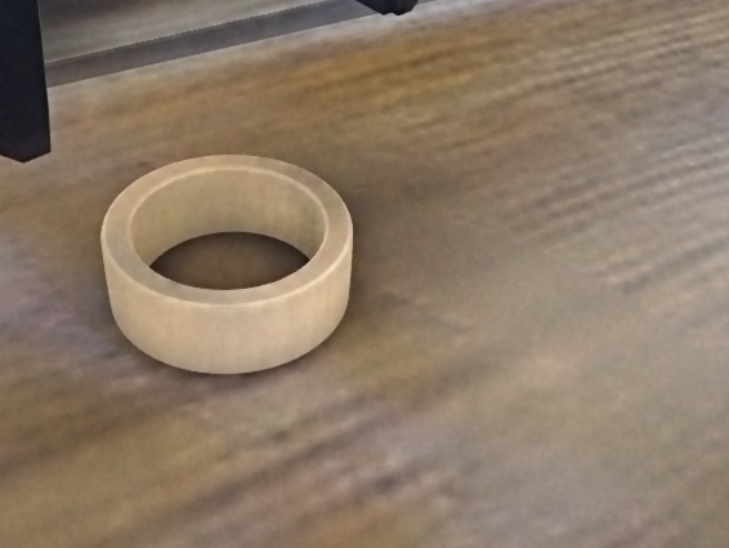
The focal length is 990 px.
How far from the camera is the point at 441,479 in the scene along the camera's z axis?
146 millimetres

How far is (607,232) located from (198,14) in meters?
0.112

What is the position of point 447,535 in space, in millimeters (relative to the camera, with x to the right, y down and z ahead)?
(12, 37, 139)

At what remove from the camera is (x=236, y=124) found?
0.216 meters

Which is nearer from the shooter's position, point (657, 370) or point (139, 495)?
point (139, 495)

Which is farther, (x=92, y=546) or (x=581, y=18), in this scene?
(x=581, y=18)

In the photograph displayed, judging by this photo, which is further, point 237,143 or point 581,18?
point 581,18

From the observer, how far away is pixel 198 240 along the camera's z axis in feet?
0.609

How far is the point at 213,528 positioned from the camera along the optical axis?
0.452 feet

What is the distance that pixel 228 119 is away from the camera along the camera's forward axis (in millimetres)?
218

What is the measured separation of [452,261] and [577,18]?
11.1 cm

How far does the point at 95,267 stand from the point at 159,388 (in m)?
0.032

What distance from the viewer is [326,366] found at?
0.534ft

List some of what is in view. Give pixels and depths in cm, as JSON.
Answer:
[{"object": "wooden ring", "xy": [180, 330], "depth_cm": 15.4}]

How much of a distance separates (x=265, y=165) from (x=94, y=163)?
44 mm

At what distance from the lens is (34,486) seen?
14.1 cm

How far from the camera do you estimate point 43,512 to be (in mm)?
138

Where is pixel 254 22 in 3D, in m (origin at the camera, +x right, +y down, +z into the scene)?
(-0.027, -0.061, 0.242)
